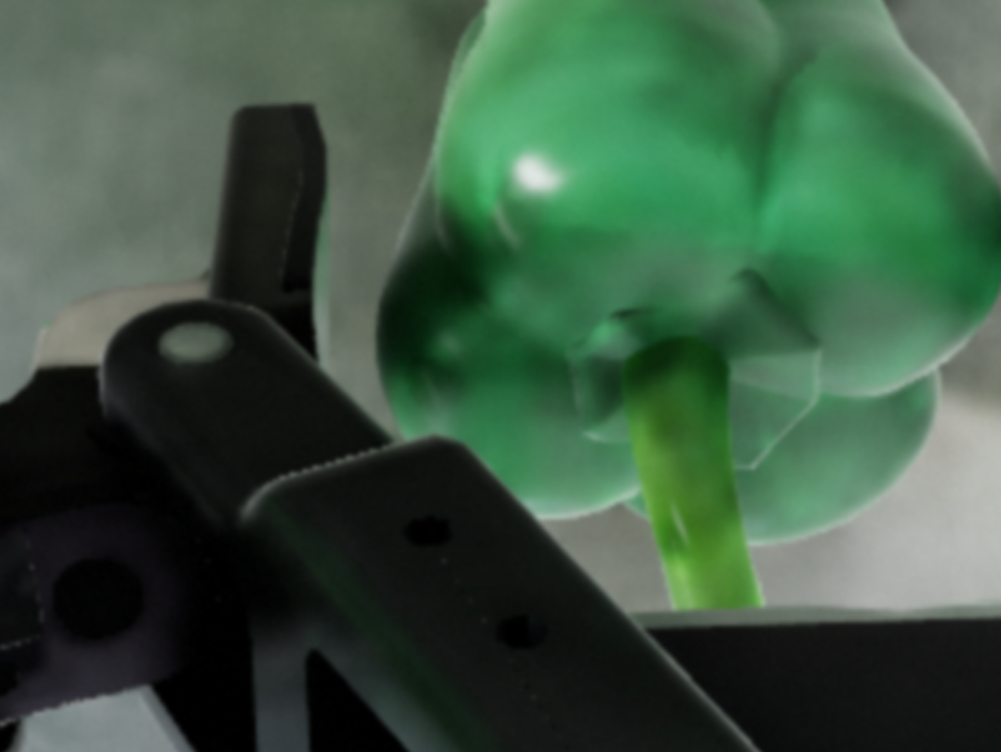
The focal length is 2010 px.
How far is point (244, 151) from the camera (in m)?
0.154
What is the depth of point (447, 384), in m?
0.153
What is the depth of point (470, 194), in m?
0.146
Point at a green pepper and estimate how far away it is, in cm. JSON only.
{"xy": [640, 231], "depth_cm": 14.2}
